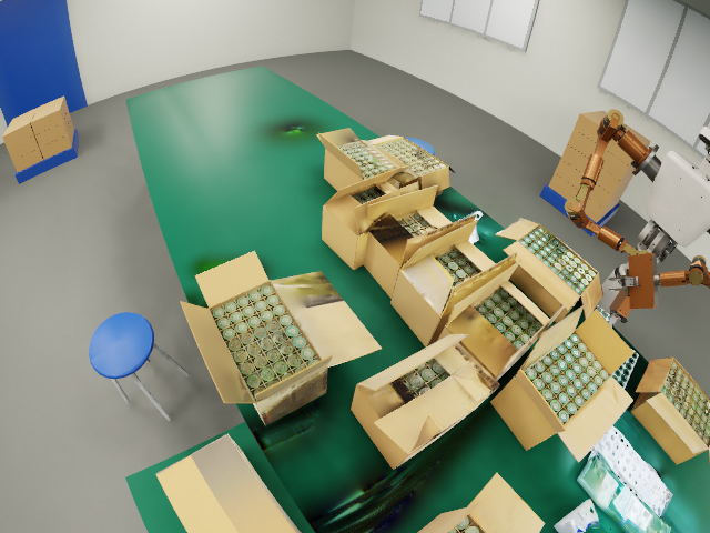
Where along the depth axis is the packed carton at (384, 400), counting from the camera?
0.732m
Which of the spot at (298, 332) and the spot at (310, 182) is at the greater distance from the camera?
The spot at (310, 182)
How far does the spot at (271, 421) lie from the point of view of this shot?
0.814m
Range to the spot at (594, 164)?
1.152m
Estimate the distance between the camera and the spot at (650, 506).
0.635m
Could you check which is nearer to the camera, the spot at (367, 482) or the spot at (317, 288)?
The spot at (367, 482)
